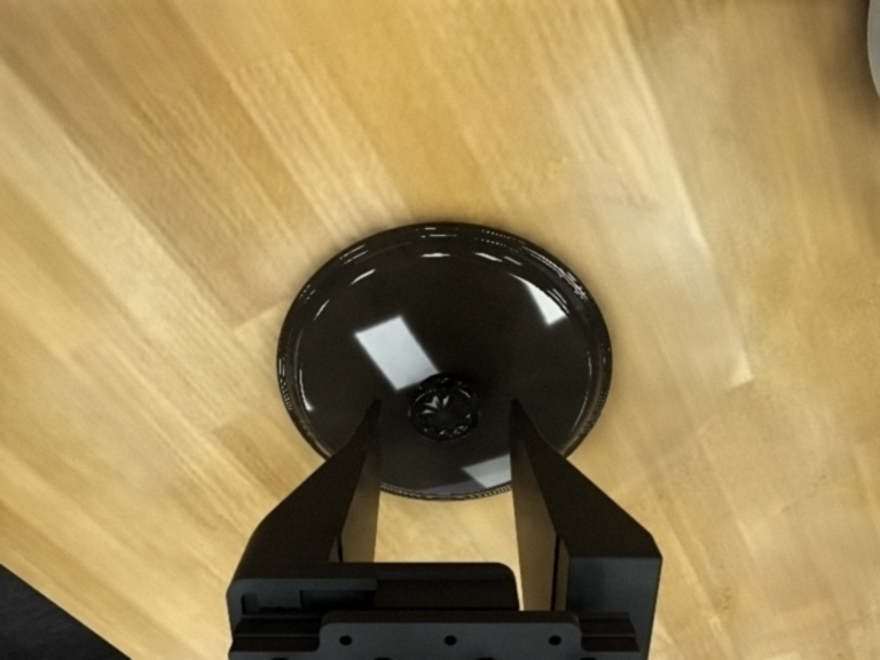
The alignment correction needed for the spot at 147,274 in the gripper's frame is ten centimetres left and four centimetres up.
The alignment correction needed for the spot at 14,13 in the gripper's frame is twelve centimetres left and twelve centimetres up.
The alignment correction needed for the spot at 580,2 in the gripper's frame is four centimetres right and twelve centimetres up.
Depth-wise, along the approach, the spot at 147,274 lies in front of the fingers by two centimetres.
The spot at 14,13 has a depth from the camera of eighteen centimetres.
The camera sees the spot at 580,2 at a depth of seventeen centimetres.
